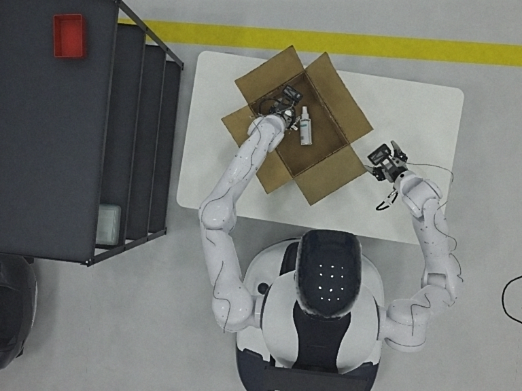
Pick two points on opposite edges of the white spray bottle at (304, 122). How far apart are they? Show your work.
True size ≈ 14.0 cm
Endpoints: (304, 106), (306, 144)
Apparent size = sqrt((306 - 304)^2 + (144 - 106)^2) = 38 px
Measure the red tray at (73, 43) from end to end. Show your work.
True size ≈ 13.2 cm
Endpoints: (70, 14), (70, 59)
Apparent size = 59 - 14 = 45 px
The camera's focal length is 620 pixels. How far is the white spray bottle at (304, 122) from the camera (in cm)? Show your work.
Depth = focal length * true size / apparent size = 620 * 14.0 / 38 = 228.4 cm
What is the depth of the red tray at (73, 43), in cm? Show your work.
Depth = focal length * true size / apparent size = 620 * 13.2 / 45 = 181.9 cm
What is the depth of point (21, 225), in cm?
192.0
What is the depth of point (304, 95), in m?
2.31
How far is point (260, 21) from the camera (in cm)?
290.8
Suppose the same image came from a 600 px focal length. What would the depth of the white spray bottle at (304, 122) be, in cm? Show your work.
Depth = focal length * true size / apparent size = 600 * 14.0 / 38 = 221.1 cm
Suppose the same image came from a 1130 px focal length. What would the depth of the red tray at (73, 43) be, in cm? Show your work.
Depth = focal length * true size / apparent size = 1130 * 13.2 / 45 = 331.5 cm
